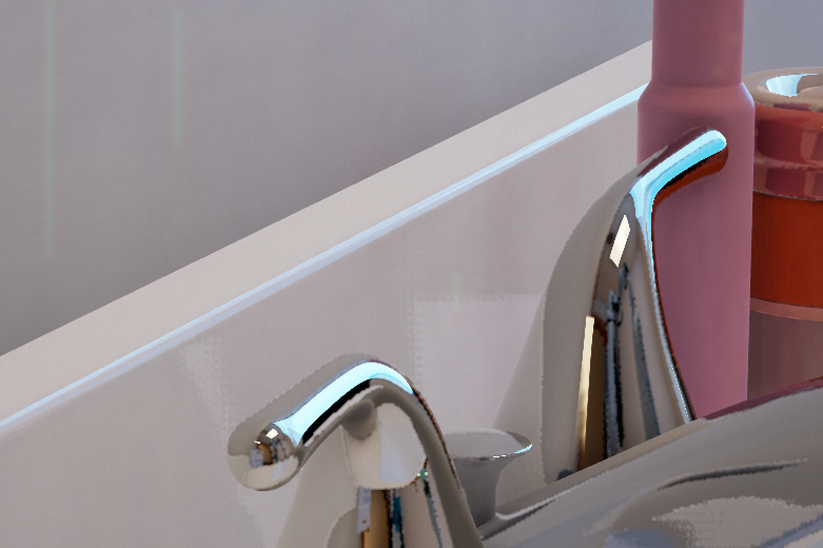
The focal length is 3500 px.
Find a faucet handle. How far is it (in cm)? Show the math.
Position in the image: (385, 500)
Opposite edges: (282, 528), (441, 432)
Apparent span = sqrt((441 - 282)^2 + (528 - 432)^2) = 186 px
Physical span: about 2.6 cm
Distance from the camera = focal length * physical span / apparent span = 3500 * 2.6 / 186 = 48.9 cm
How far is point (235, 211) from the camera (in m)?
0.629
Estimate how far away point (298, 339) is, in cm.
58.1
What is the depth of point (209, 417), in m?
0.548
